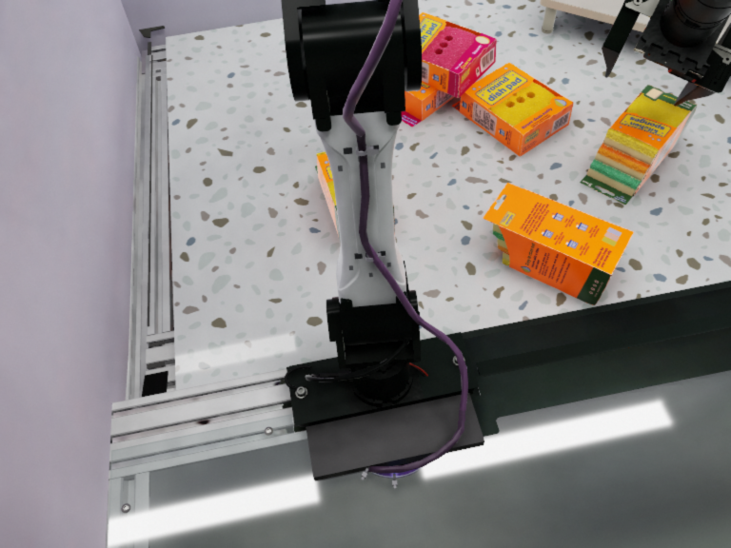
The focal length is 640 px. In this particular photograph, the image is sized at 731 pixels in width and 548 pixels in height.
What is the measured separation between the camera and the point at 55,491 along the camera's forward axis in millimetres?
549

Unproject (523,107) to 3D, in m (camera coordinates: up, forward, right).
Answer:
(0.238, 0.919, 0.227)

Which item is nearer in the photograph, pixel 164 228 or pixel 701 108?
pixel 164 228

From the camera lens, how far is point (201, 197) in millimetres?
909

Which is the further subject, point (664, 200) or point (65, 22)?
point (664, 200)

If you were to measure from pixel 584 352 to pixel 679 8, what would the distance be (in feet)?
1.230

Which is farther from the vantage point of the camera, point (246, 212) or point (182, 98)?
point (182, 98)

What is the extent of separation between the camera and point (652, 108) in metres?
0.862

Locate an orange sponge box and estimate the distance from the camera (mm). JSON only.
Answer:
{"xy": [533, 224], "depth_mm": 760}

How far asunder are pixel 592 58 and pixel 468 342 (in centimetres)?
57.6

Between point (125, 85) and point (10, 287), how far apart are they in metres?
0.605

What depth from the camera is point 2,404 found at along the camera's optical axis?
1.596 feet

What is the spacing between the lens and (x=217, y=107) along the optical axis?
3.348ft

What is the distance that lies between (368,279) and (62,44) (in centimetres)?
49.6

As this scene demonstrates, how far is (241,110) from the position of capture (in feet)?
3.324

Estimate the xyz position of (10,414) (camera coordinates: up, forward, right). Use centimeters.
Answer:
(-10.9, 49.6, -27.5)

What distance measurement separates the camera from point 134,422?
0.713 meters

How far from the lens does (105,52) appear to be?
948 millimetres
